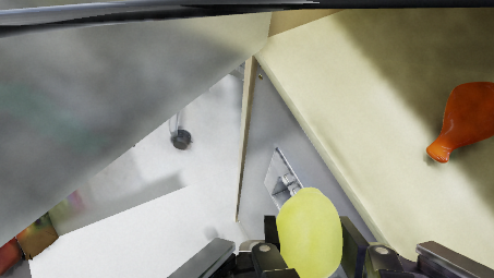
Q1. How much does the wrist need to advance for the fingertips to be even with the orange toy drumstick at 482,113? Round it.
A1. roughly 0.07 metres

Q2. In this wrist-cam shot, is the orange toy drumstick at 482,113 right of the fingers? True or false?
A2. true

